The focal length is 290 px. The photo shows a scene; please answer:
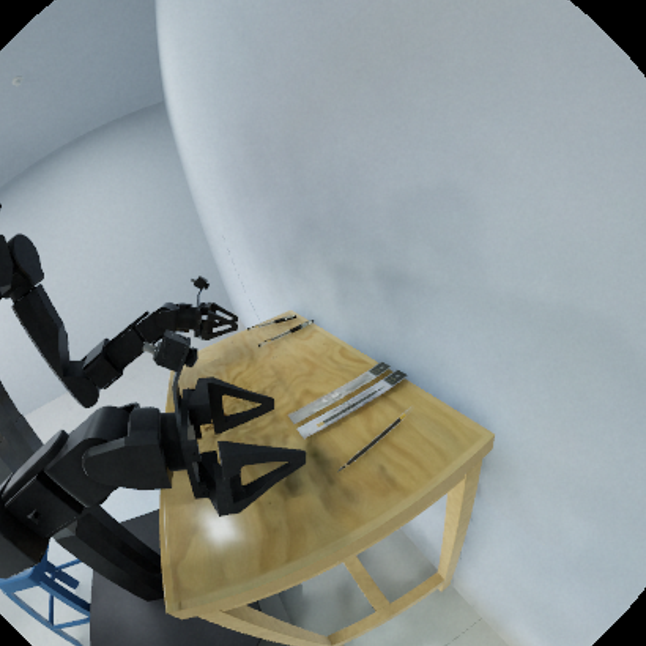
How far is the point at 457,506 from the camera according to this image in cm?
31.4

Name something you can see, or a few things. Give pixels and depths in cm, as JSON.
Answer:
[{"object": "empty refill packet", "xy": [374, 372], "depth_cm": 44.3}]

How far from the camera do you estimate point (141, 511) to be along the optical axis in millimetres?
1020

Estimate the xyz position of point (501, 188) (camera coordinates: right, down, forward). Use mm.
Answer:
(129, -98, 166)

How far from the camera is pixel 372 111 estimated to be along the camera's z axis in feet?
0.771

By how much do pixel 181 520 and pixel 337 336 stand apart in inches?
17.62

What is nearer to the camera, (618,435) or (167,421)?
(618,435)

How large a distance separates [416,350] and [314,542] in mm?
256

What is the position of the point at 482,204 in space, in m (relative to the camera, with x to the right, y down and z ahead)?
(0.124, -0.092, 0.188)

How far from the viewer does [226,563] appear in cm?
20.3

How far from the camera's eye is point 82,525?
362 mm

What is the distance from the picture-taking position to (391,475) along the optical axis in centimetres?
26.7

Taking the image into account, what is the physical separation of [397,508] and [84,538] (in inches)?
25.89

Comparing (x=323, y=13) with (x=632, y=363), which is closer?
(x=632, y=363)

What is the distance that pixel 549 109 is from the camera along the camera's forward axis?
10.2 centimetres

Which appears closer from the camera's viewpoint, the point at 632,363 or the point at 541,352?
the point at 632,363

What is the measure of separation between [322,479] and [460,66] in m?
0.400

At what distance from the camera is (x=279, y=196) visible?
1.845 feet
